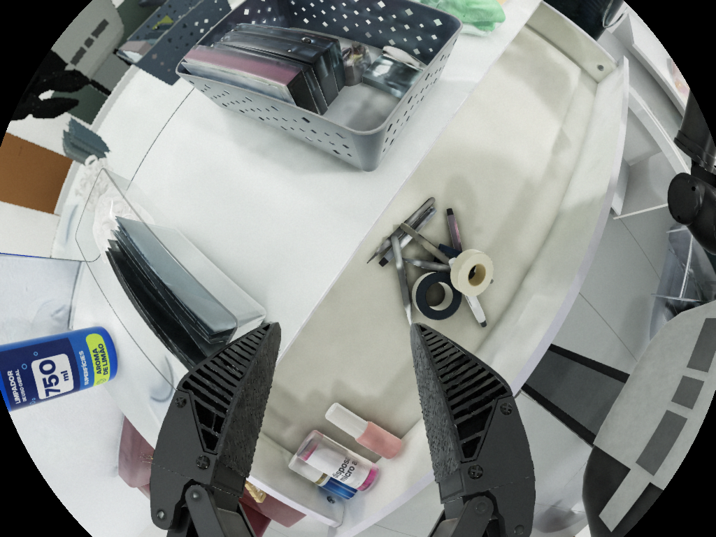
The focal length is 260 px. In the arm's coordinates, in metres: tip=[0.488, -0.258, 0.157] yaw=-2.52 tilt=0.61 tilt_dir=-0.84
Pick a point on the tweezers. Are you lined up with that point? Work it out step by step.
Tweezers: at (405, 287)
Spot straight below the gripper: (365, 292)
Gap right in the picture ≈ 0.048 m
Gap up in the picture ≈ 0.006 m
Picture right, in the arm's axes = (cos(yaw), sin(yaw)) = (cos(-2.52), sin(-2.52)) = (-0.813, -0.582)
Picture up, in the arm's axes = (-sin(yaw), cos(yaw)) = (0.582, -0.813)
Move = gap right * picture right + gap up * picture up = 0.048 * (-0.813, -0.582) + 0.006 * (0.582, -0.813) = (-0.036, -0.033) m
Target = tip + move = (0.488, -0.258) + (-0.036, -0.033) = (0.452, -0.291) m
Distance to move = sqrt((-0.036)^2 + (-0.033)^2) = 0.049 m
Lined up (within 0.02 m)? 0.049 >= 0.02, so no
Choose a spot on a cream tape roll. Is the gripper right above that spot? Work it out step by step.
Cream tape roll: at (463, 270)
Spot straight below the gripper: (365, 292)
Gap right in the picture ≈ 0.100 m
Gap up in the picture ≈ 0.025 m
Picture right, in the arm's axes = (cos(yaw), sin(yaw)) = (cos(-2.52), sin(-2.52)) = (-0.813, -0.582)
Picture up, in the arm's axes = (-sin(yaw), cos(yaw)) = (0.582, -0.813)
Move = gap right * picture right + gap up * picture up = 0.100 * (-0.813, -0.582) + 0.025 * (0.582, -0.813) = (-0.067, -0.079) m
Target = tip + move = (0.488, -0.258) + (-0.067, -0.079) = (0.421, -0.337) m
Distance to move = sqrt((-0.067)^2 + (-0.079)^2) = 0.104 m
Lined up (within 0.02 m)? 0.104 >= 0.02, so no
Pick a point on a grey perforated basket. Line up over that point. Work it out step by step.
Grey perforated basket: at (368, 111)
Spot straight below the gripper: (365, 292)
Gap right in the picture ≈ 0.011 m
Gap up in the picture ≈ 0.156 m
Picture right, in the arm's axes = (cos(yaw), sin(yaw)) = (cos(-2.52), sin(-2.52)) = (-0.813, -0.582)
Picture up, in the arm's axes = (-sin(yaw), cos(yaw)) = (0.582, -0.813)
Move = gap right * picture right + gap up * picture up = 0.011 * (-0.813, -0.582) + 0.156 * (0.582, -0.813) = (0.082, -0.133) m
Target = tip + move = (0.488, -0.258) + (0.082, -0.133) = (0.570, -0.391) m
Distance to move = sqrt(0.082^2 + (-0.133)^2) = 0.156 m
Lined up before moving (within 0.02 m)? 0.156 >= 0.02, so no
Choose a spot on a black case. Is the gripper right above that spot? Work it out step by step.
Black case: at (322, 65)
Spot straight below the gripper: (365, 292)
Gap right in the picture ≈ -0.019 m
Gap up in the picture ≈ 0.167 m
Picture right, in the arm's axes = (cos(yaw), sin(yaw)) = (cos(-2.52), sin(-2.52)) = (-0.813, -0.582)
Picture up, in the arm's axes = (-sin(yaw), cos(yaw)) = (0.582, -0.813)
Move = gap right * picture right + gap up * picture up = -0.019 * (-0.813, -0.582) + 0.167 * (0.582, -0.813) = (0.113, -0.125) m
Target = tip + move = (0.488, -0.258) + (0.113, -0.125) = (0.601, -0.383) m
Distance to move = sqrt(0.113^2 + (-0.125)^2) = 0.169 m
Lined up (within 0.02 m)? 0.169 >= 0.02, so no
